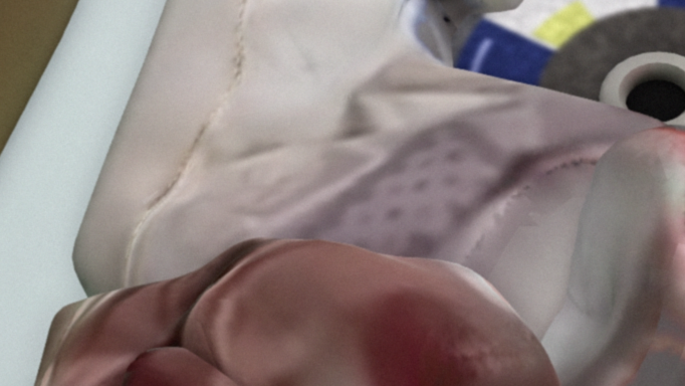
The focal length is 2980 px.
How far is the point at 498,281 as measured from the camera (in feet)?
2.122

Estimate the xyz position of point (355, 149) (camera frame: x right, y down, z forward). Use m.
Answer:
(0.003, -0.010, 0.680)

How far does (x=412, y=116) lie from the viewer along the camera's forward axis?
68.3cm

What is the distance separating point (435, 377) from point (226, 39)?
5.49 inches

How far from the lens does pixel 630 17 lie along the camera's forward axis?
2.336ft

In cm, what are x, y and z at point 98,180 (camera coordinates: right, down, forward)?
(-5.8, -0.3, 70.4)

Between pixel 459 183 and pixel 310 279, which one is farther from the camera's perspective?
pixel 459 183

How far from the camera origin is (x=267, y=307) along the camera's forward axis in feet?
1.996

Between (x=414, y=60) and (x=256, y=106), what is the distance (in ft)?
0.126

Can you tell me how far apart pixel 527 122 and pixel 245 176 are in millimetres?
66

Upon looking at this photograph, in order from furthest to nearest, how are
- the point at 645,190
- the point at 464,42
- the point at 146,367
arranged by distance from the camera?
the point at 464,42 > the point at 645,190 > the point at 146,367

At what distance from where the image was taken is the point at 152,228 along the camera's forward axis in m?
0.674

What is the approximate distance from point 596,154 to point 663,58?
44 mm

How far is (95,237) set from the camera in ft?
2.267

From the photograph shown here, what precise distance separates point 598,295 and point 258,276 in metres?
0.083

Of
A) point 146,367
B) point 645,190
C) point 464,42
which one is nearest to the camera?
point 146,367

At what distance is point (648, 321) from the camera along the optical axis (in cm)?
63.7

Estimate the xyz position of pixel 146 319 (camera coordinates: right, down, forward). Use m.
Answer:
(-0.042, 0.027, 0.631)

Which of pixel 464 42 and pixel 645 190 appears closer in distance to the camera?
pixel 645 190

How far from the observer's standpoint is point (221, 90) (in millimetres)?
705

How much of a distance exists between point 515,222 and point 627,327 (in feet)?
0.117

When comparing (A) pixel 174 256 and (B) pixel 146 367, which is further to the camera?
(A) pixel 174 256

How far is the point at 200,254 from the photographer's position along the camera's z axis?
0.664 meters
